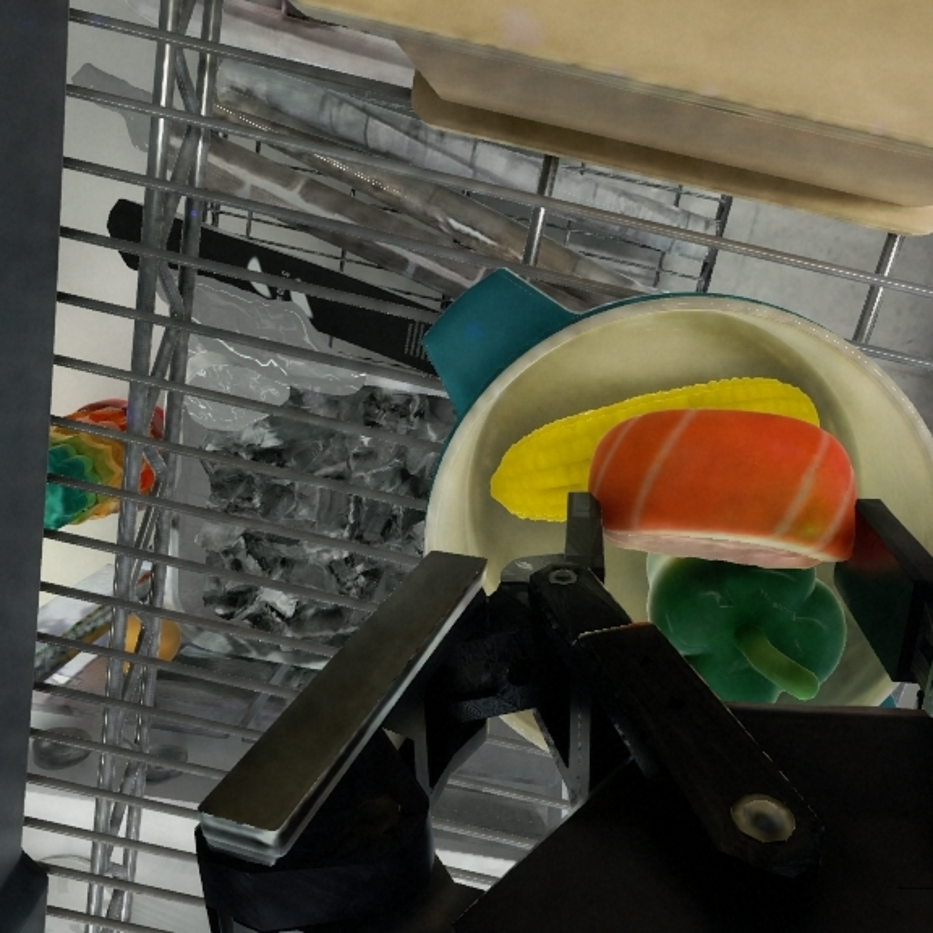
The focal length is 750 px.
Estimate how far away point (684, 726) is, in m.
0.085
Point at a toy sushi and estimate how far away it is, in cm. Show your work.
Location: (754, 475)
Endpoints: (589, 468), (855, 501)
Apparent span = √((855 - 589)² + (501 - 468)²) = 268 px
Physical span ≈ 5.5 cm
Depth = focal length × physical span / apparent span = 750 × 5.5 / 268 = 15.4 cm
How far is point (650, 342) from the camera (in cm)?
22.2
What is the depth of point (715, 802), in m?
0.074
